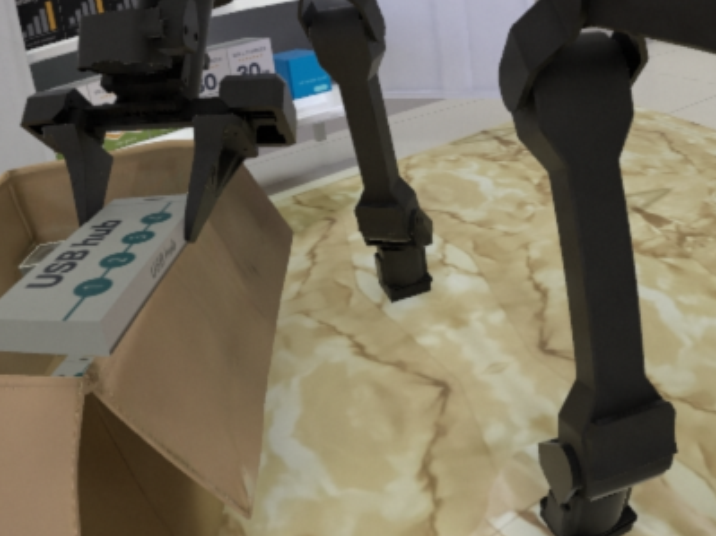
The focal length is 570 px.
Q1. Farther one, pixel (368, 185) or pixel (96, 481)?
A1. Pixel (368, 185), it's more distant.

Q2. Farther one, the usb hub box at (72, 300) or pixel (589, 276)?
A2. Pixel (589, 276), it's more distant.

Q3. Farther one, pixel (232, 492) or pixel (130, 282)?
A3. Pixel (232, 492), it's more distant.

